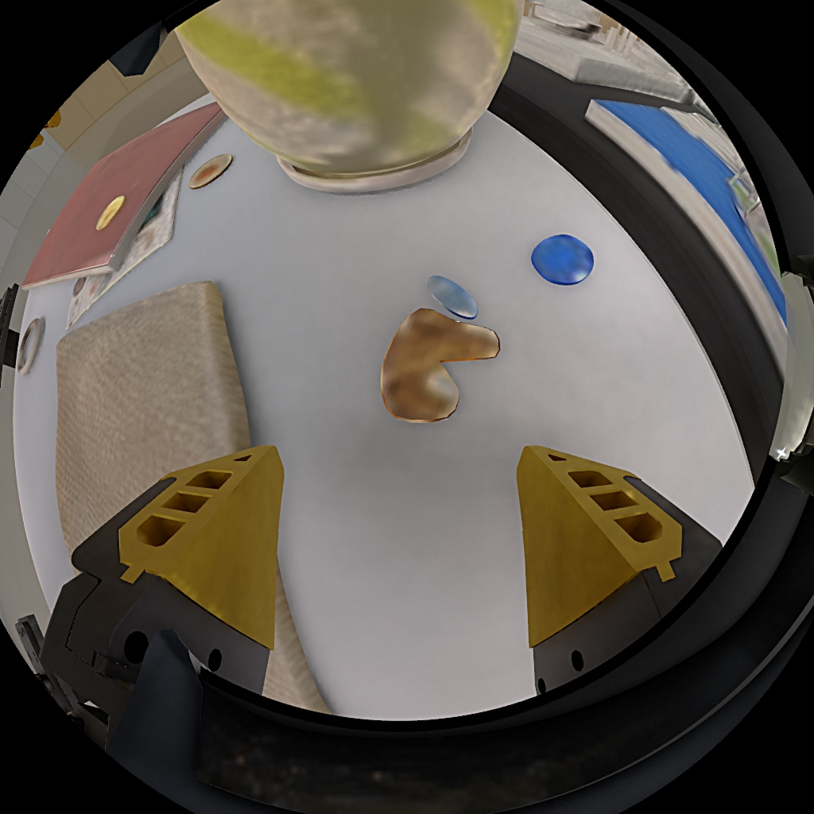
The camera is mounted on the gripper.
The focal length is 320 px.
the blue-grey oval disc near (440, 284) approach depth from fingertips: 8.4 cm
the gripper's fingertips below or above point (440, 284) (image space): below
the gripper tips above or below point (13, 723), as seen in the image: above
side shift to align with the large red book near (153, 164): 26.2 cm to the left
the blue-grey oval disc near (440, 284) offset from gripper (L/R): 2.0 cm to the right
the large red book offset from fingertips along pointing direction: 23.8 cm
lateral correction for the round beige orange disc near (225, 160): left
